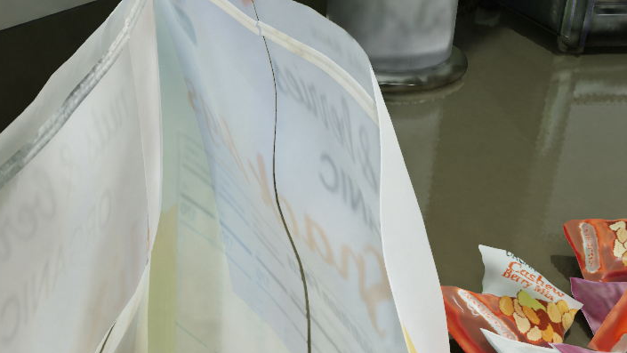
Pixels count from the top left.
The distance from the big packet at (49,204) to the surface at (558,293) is 41 cm.
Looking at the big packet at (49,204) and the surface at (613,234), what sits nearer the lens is the big packet at (49,204).
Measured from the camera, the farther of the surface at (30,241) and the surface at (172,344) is the surface at (172,344).
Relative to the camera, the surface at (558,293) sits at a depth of 53 cm.
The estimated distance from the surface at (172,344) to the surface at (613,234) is 33 cm.
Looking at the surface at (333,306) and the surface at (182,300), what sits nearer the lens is the surface at (333,306).
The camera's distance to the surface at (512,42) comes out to 104 cm.
